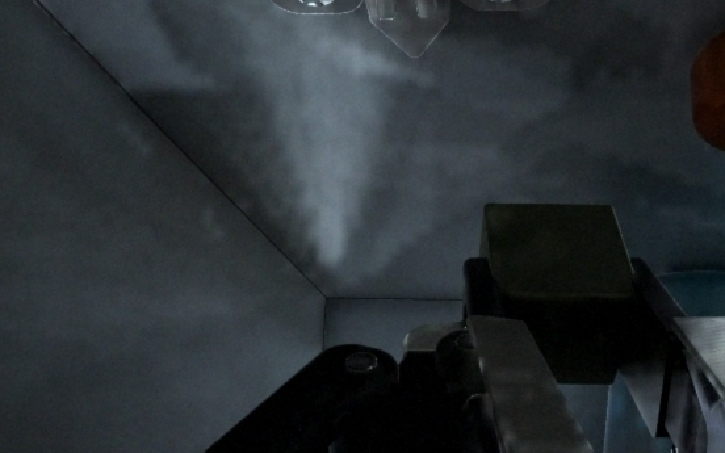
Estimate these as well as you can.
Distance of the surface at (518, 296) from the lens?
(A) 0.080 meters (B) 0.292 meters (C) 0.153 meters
(C) 0.153 meters
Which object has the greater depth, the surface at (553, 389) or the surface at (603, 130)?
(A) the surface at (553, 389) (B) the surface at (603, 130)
(B) the surface at (603, 130)
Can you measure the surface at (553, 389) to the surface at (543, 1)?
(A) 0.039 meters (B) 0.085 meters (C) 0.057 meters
(C) 0.057 meters
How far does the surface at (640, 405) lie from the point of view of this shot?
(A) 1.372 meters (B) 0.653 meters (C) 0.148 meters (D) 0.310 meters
(C) 0.148 meters
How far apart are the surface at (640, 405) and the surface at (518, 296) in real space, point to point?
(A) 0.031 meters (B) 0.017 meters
(A) 0.031 meters
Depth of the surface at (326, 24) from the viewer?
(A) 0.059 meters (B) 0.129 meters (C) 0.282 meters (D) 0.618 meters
(B) 0.129 meters
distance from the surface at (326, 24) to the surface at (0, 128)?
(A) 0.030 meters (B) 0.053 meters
(B) 0.053 meters
